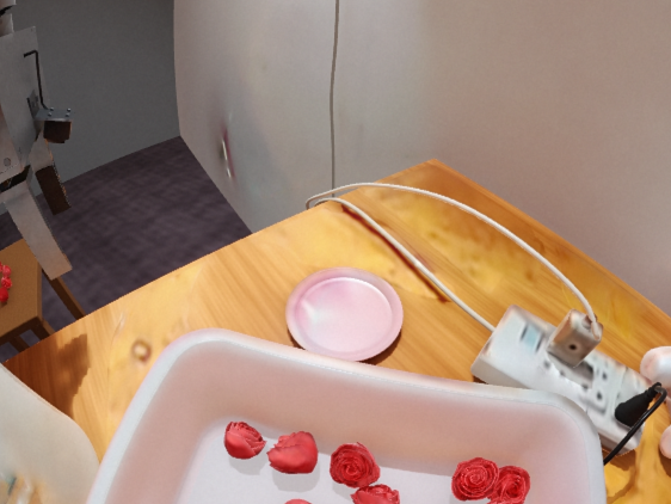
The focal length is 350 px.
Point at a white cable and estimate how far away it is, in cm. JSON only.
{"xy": [423, 268], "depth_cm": 32.7}
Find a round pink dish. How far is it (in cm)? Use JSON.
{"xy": [365, 321], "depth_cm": 30.7}
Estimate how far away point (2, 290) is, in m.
0.403
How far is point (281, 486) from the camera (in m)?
0.189
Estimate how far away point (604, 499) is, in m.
0.135
